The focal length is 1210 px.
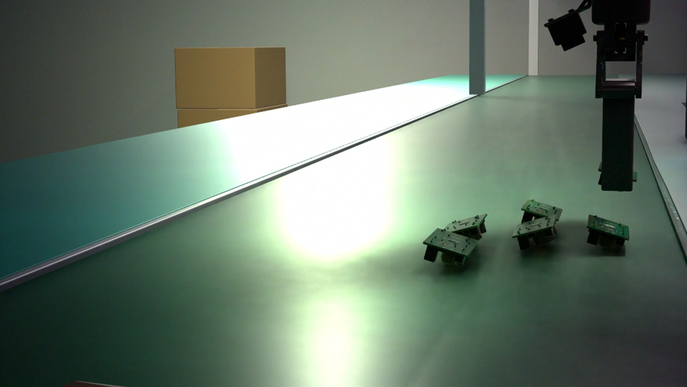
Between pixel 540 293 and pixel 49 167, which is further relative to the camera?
pixel 49 167

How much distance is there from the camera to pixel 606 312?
0.624 metres

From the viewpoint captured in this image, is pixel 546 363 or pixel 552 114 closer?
pixel 546 363

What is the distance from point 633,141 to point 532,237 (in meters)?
0.105

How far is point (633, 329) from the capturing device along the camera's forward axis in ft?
1.923

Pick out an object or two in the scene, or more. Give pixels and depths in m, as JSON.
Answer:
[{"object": "green circuit board", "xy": [439, 239], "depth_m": 0.758}]

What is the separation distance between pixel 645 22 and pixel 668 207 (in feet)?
0.643

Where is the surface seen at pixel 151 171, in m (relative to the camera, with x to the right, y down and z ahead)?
(-0.208, -0.024, 1.311)

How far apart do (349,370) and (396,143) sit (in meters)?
1.210

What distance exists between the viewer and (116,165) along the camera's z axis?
1382mm

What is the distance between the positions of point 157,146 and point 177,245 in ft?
2.692

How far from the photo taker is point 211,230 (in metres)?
0.915

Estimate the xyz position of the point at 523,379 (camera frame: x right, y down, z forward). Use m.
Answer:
(0.074, 0.077, 0.500)

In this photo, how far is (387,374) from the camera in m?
0.509

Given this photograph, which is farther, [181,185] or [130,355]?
[181,185]

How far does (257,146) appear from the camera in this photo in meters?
1.633

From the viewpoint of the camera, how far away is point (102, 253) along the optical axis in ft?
2.686

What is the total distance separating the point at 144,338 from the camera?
0.576 metres
